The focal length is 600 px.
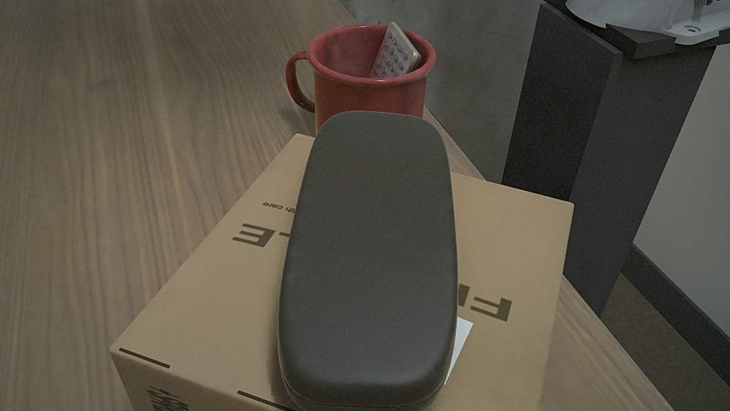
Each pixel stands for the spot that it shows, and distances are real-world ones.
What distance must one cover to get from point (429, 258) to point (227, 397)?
84 mm

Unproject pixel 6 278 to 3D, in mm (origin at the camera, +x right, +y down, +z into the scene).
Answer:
(-213, 43, 357)

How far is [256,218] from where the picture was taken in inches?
10.65

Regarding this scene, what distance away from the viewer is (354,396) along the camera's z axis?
0.178 metres

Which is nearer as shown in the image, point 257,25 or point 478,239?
point 478,239

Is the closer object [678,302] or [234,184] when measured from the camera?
[234,184]

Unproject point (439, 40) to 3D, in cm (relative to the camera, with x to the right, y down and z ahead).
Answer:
(15.0, -33.1, 121.1)

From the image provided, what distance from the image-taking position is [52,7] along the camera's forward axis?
66.6 centimetres

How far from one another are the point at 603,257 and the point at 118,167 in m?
0.670

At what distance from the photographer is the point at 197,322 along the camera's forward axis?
22.5 centimetres

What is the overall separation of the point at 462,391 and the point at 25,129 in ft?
1.400

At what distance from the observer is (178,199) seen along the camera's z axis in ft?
1.373

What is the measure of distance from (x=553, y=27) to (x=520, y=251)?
0.524 meters

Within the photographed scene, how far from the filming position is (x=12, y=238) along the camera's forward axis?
384 mm

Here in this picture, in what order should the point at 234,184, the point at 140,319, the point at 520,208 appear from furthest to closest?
the point at 234,184 → the point at 520,208 → the point at 140,319

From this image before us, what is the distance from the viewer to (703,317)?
135.9 cm

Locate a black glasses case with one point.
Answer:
(381, 350)

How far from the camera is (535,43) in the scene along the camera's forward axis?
2.443 feet
